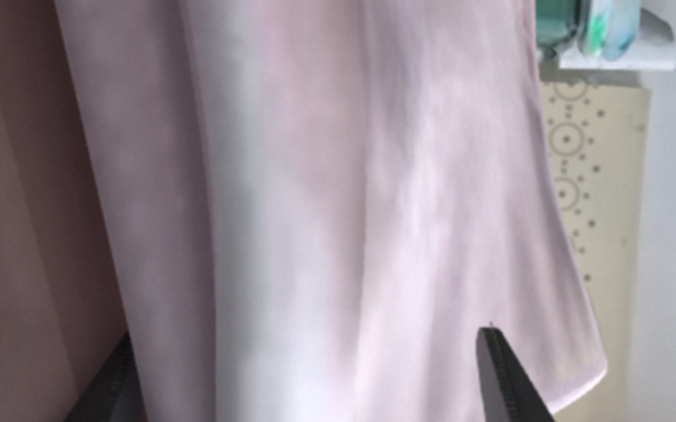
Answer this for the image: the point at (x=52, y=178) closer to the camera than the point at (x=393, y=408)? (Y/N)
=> Y
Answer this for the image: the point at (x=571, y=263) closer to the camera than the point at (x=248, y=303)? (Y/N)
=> N
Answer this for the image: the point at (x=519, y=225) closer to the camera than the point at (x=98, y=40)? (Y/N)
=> N
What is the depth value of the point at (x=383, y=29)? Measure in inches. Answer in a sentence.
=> The camera is 4.1 in from the point at (x=383, y=29).
